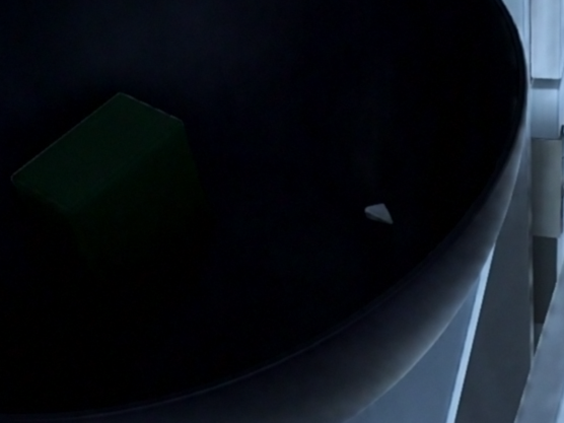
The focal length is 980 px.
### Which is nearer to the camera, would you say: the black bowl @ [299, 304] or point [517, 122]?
point [517, 122]

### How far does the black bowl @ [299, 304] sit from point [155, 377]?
about 40 mm

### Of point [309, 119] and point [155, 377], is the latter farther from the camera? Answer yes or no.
no

